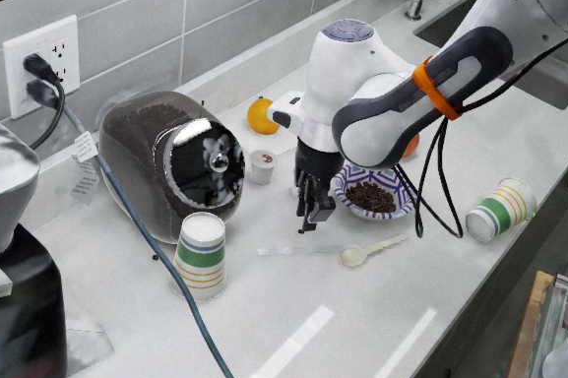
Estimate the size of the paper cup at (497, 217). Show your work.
Physical size ≈ 13.2 cm
Endpoints: (476, 239), (529, 187)
Apparent size = √((529 - 476)² + (239 - 187)²) = 74 px
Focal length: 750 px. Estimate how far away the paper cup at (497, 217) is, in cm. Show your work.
Distance = focal length · physical size / apparent size = 750 · 13.2 / 74 = 133.8 cm
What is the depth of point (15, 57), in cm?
94.6
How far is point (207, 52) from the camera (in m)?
1.318
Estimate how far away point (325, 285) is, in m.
1.188
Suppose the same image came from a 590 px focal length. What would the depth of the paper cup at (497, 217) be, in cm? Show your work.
Distance = focal length · physical size / apparent size = 590 · 13.2 / 74 = 105.2 cm
